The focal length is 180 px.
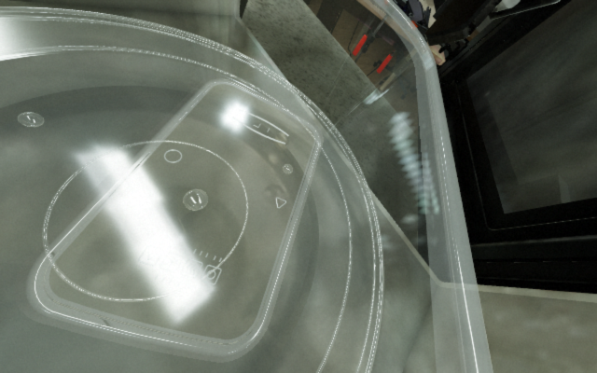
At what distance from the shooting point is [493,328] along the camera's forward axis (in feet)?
0.340

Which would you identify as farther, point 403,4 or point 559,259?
point 403,4

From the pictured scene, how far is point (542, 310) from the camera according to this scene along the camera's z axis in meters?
0.093

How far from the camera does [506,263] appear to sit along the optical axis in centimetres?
12.6

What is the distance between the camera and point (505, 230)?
14.4 cm

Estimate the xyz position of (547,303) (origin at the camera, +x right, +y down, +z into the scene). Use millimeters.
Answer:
(133, 63, 95)

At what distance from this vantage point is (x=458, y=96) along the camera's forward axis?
27.0cm

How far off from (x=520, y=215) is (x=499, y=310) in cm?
8.9

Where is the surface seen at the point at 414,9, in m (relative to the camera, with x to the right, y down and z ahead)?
(0.501, -0.762, 0.761)

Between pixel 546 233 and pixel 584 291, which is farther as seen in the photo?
pixel 546 233

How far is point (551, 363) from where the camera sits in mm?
83

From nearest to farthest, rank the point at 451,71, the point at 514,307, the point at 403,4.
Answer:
the point at 514,307
the point at 451,71
the point at 403,4

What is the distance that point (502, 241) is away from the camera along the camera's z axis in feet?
0.472

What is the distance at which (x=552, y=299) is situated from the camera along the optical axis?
0.311 ft

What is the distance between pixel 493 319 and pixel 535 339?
16 millimetres

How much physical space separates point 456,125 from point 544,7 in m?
0.157

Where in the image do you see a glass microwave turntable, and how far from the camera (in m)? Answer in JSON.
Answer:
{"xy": [48, 305], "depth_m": 0.066}

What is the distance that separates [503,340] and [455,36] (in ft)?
0.543
